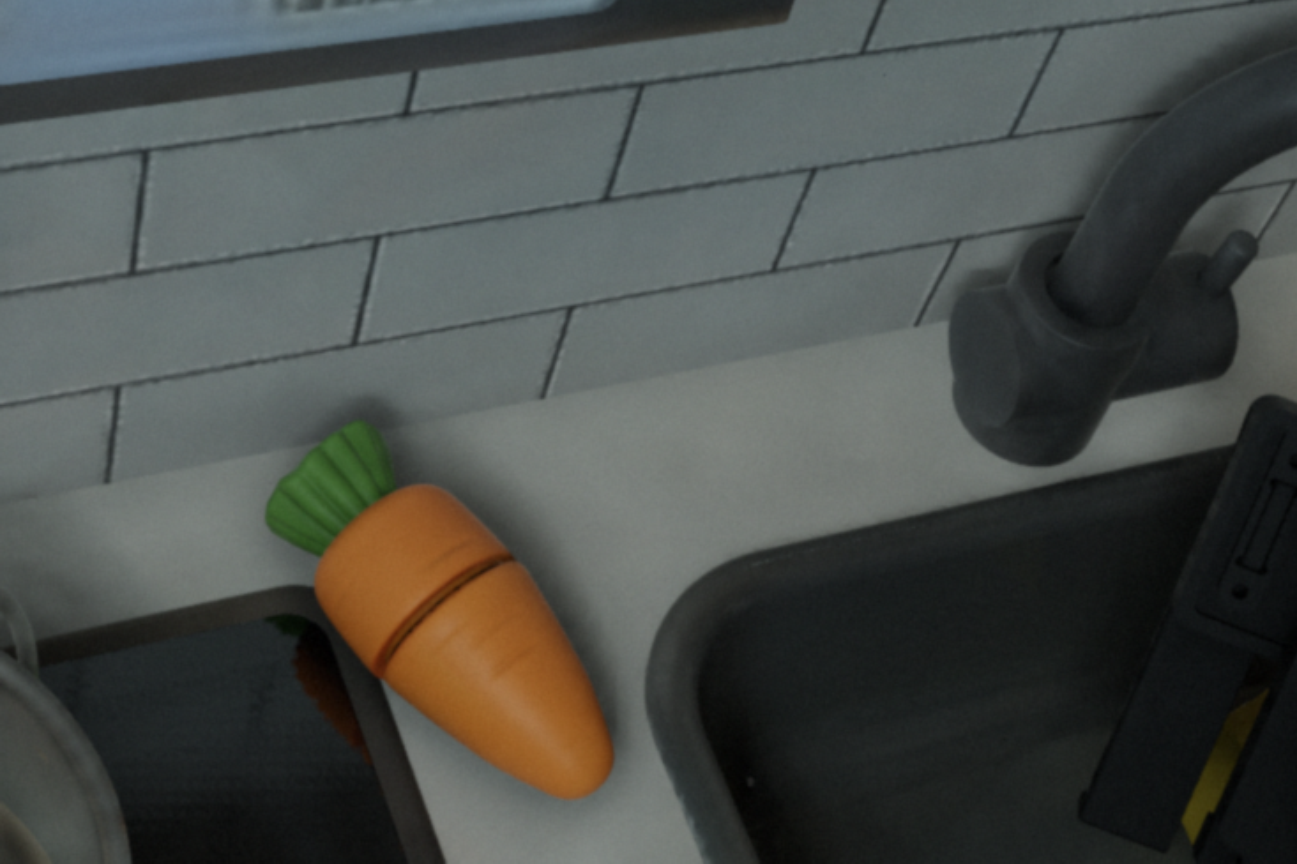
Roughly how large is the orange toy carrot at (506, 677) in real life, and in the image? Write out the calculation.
True size ~ 4.9 cm
Edge pixels: (435, 606), (607, 778)
Size in pixels = sqrt((607 - 435)**2 + (778 - 606)**2) = 243 px
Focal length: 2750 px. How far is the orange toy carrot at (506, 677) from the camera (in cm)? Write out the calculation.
Depth = focal length * true size / size in pixels = 2750 * 4.9 / 243 = 55.5 cm
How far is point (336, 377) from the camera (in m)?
0.589
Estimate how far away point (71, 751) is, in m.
0.490
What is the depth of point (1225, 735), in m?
0.658
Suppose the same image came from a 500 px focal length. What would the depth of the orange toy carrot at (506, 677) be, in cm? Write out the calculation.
Depth = focal length * true size / size in pixels = 500 * 4.9 / 243 = 10.1 cm
